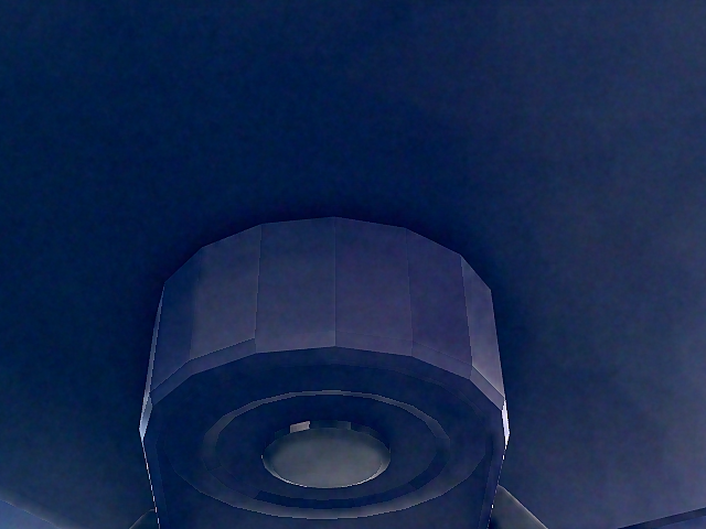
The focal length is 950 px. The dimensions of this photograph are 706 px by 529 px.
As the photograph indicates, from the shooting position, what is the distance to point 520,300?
0.088 m

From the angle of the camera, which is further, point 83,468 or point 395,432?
point 83,468

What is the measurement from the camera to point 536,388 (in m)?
0.101

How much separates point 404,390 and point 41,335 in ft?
0.128

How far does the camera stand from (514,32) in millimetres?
64

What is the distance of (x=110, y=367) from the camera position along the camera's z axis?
96 mm

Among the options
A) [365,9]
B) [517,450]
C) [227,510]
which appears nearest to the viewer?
[365,9]

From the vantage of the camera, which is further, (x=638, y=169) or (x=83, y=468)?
(x=83, y=468)

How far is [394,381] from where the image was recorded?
0.234 feet

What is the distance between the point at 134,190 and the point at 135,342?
22 mm

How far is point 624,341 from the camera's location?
0.308ft

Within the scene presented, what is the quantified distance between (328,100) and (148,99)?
13 millimetres

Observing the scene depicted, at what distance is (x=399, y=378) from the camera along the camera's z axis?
0.233ft

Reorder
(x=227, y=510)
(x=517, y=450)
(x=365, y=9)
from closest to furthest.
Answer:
(x=365, y=9) → (x=227, y=510) → (x=517, y=450)

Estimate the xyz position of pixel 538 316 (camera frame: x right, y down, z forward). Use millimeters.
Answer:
(18, 5, 90)

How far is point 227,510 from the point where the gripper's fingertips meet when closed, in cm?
2.8

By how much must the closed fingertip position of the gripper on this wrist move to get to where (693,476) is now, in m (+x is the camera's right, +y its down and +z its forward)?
(0.046, -0.006, 0.004)

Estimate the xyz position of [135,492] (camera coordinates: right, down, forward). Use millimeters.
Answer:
(-27, 28, 118)

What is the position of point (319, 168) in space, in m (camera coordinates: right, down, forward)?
(-0.003, -0.008, 0.074)

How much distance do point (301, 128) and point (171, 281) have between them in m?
0.019

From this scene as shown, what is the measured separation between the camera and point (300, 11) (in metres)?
0.063

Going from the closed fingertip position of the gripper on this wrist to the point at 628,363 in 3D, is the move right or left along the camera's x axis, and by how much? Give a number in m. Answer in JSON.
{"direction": "right", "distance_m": 0.032}

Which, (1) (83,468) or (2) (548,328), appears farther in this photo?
(1) (83,468)

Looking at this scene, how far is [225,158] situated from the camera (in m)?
0.073
